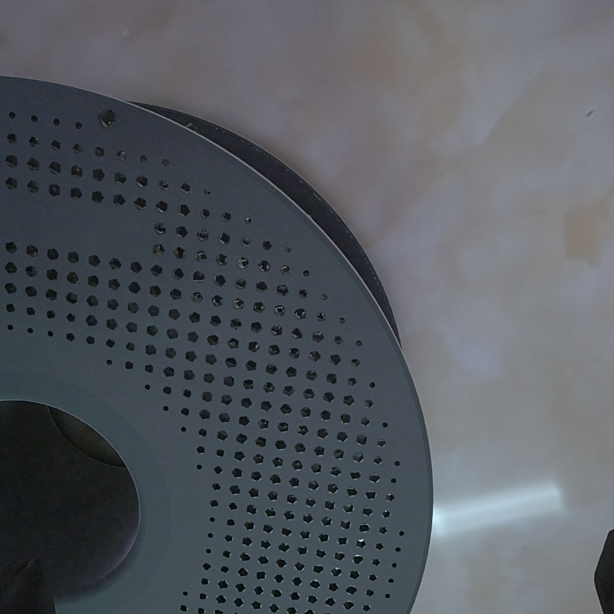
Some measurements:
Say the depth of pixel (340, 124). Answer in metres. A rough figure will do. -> 0.18
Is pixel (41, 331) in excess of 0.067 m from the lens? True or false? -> True
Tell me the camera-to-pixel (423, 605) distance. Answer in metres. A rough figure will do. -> 0.23
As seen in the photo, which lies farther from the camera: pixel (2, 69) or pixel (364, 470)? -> pixel (2, 69)
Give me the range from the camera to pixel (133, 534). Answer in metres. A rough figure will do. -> 0.17
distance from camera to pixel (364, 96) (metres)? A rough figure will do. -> 0.18
